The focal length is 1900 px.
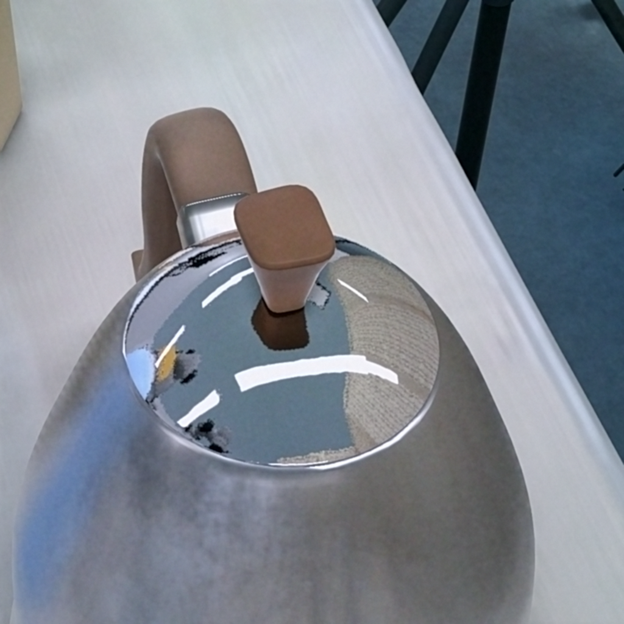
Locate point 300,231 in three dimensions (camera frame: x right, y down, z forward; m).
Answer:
(-0.003, -0.018, 0.433)

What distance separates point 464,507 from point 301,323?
0.063 meters

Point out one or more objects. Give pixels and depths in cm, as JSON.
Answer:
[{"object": "silver kettle lid", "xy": [323, 317], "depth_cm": 45.0}]

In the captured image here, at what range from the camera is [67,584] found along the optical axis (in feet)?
1.570

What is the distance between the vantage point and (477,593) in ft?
1.566

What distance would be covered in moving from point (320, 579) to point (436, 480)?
1.45 inches

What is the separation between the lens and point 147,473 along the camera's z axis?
451 mm

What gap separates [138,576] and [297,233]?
0.095m

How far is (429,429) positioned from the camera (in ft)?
1.490

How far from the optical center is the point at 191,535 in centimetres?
44.8

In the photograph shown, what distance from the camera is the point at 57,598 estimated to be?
0.484 metres

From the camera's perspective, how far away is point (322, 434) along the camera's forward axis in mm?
441

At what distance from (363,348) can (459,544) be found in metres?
0.057

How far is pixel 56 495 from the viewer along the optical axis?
481 mm

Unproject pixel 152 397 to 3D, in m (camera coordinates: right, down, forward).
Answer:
(-0.038, 0.020, 0.450)
